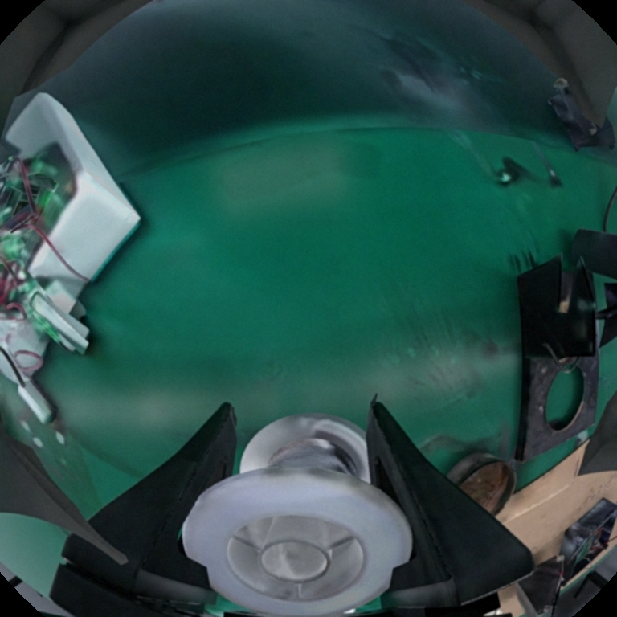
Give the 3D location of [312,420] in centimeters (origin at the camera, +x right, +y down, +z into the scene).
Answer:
(0.2, 4.9, 11.5)

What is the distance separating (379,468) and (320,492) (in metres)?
0.036

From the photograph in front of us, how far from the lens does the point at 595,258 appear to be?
14.6 centimetres

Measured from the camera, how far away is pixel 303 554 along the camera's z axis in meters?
0.067

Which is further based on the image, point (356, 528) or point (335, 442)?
point (335, 442)

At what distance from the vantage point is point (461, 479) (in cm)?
15.1

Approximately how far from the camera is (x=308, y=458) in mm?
90

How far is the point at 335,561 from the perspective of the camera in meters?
0.068

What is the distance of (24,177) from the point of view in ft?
0.390

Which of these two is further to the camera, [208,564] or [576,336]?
[576,336]

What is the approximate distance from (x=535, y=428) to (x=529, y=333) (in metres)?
0.082

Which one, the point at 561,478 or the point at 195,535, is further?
the point at 561,478

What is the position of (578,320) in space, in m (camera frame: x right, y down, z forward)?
(0.165, 0.007, 0.114)

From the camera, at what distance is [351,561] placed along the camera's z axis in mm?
62

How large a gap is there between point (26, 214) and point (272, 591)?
26.8 centimetres

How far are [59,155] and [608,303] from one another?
0.495m

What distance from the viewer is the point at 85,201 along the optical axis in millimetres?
147
